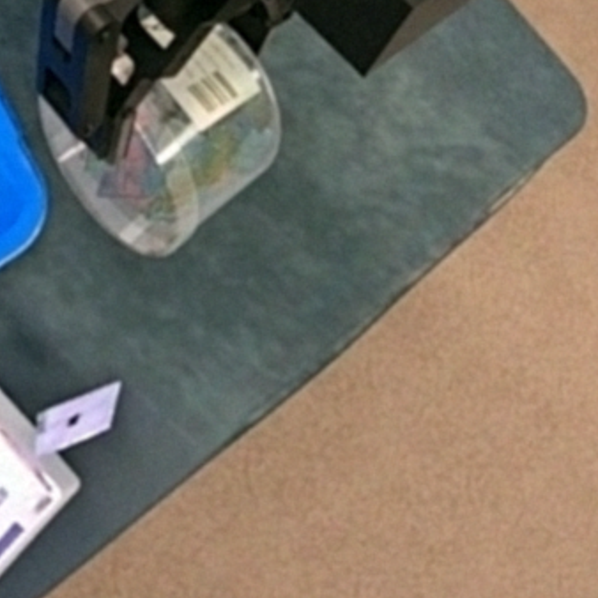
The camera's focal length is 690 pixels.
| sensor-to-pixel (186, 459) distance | 389 millimetres. |
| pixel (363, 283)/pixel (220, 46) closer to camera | Pixel (220, 46). |
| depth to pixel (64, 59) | 193 millimetres. |
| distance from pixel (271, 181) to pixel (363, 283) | 89 millimetres. |
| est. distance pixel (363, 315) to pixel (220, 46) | 207 millimetres. |
